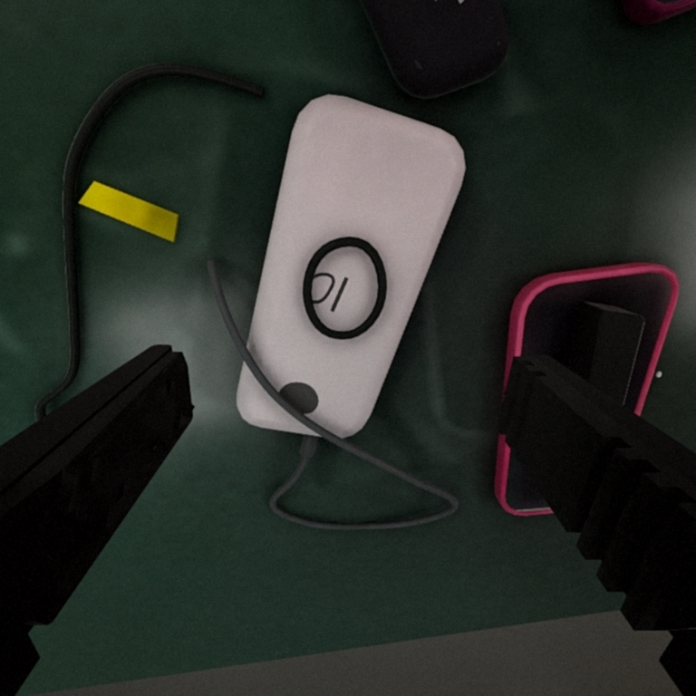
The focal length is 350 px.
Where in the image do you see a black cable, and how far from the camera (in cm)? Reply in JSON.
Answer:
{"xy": [68, 230], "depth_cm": 16.3}

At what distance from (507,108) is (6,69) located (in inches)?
8.28

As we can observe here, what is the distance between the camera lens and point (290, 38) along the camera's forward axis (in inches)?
5.59

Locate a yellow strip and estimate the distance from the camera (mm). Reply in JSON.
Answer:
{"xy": [97, 191], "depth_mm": 159}

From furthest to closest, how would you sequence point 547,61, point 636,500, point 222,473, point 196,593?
point 196,593, point 222,473, point 547,61, point 636,500

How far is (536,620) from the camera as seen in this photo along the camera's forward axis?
28.8 centimetres

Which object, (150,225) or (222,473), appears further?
(222,473)

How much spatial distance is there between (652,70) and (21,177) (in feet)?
0.921

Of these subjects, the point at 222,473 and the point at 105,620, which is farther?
the point at 105,620

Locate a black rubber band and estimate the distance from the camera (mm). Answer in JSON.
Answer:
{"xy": [327, 246], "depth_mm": 143}

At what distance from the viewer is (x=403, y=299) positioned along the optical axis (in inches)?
6.19

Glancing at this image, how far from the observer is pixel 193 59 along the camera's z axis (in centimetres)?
14.4

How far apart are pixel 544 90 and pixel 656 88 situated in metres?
0.049

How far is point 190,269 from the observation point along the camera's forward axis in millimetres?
176

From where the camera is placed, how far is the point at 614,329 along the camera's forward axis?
0.162 metres

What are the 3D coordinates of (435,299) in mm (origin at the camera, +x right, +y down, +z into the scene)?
(46, -26, 184)

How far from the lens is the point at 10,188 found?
16.1 centimetres

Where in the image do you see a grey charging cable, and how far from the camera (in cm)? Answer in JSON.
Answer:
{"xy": [318, 430], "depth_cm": 17.5}

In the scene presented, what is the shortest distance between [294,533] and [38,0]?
0.982ft

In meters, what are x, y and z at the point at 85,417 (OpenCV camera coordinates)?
(-0.032, 0.008, 0.042)

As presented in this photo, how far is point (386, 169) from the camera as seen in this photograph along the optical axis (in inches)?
5.38

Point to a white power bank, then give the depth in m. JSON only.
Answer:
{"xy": [390, 200], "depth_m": 0.141}
